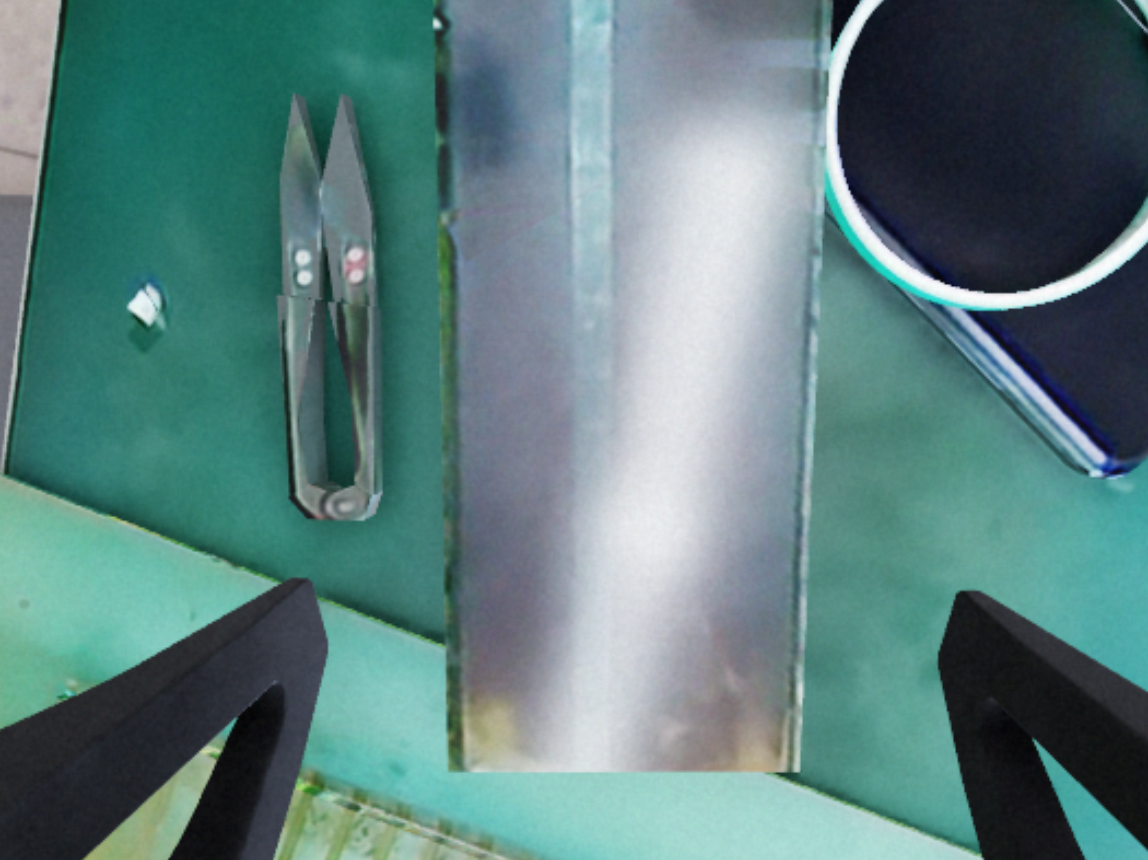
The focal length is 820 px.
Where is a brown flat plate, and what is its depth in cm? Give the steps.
Pixel: (637, 285)
Opposite edges: (437, 207), (824, 207)
Size in pixels = 824 − 437 = 387 px
Physical size ≈ 7.0 cm
Depth = focal length × physical size ÷ size in pixels = 820 × 7.0 ÷ 387 = 14.8 cm
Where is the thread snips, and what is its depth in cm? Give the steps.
Pixel: (307, 224)
Opposite edges: (325, 168), (334, 520)
Size in pixels = √((334 − 325)² + (520 − 168)²) = 352 px
Physical size ≈ 8.5 cm
Depth = focal length × physical size ÷ size in pixels = 820 × 8.5 ÷ 352 = 19.8 cm
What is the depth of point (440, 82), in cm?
14.6
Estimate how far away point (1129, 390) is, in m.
0.194
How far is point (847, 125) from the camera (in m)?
0.188
